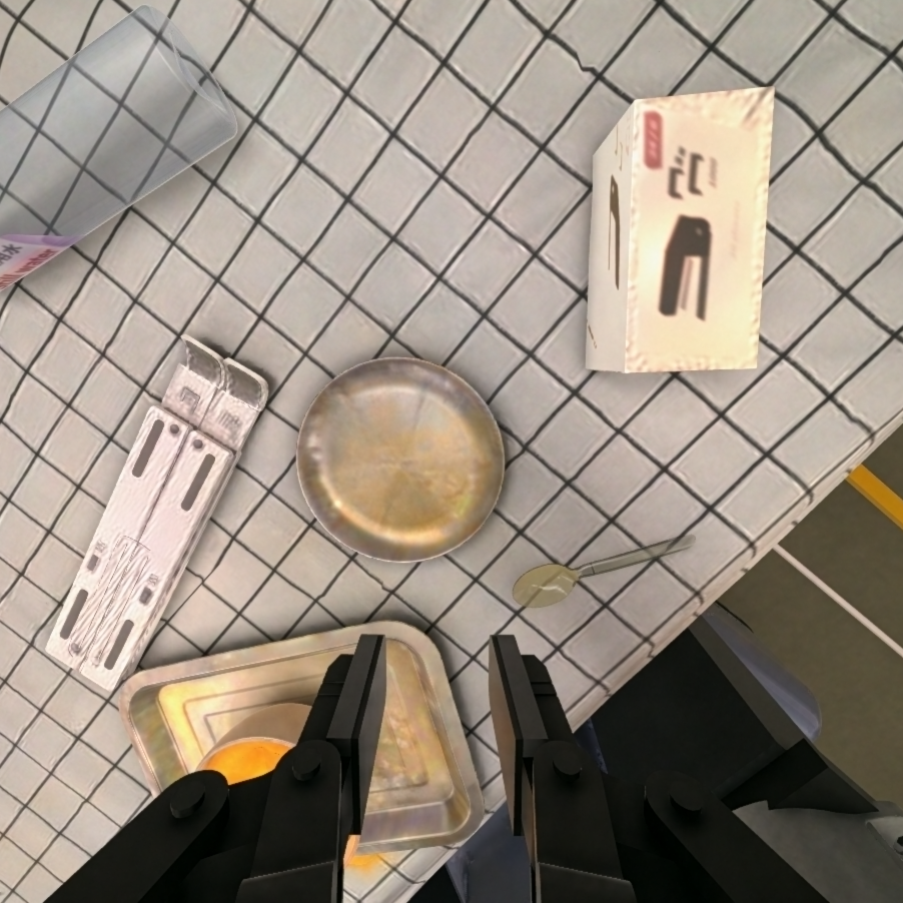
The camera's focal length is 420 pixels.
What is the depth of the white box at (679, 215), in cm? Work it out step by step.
Actual size ≈ 12.5 cm
Edge pixels: (673, 371), (684, 95)
Size in pixels = sqrt((684 - 673)^2 + (371 - 95)^2) = 276 px
Distance = focal length * actual size / size in pixels = 420 * 12.5 / 276 = 19.0 cm
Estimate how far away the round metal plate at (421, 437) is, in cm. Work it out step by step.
Actual size ≈ 14.0 cm
Edge pixels: (296, 459), (504, 459)
Size in pixels = 504 - 296 = 208 px
Distance = focal length * actual size / size in pixels = 420 * 14.0 / 208 = 28.3 cm
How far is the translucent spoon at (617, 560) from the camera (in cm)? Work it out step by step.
Actual size ≈ 12.6 cm
Edge pixels: (512, 596), (694, 535)
Size in pixels = sqrt((694 - 512)^2 + (596 - 535)^2) = 192 px
Distance = focal length * actual size / size in pixels = 420 * 12.6 / 192 = 27.6 cm
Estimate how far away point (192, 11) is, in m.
0.254
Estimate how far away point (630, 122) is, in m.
0.195
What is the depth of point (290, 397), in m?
0.287
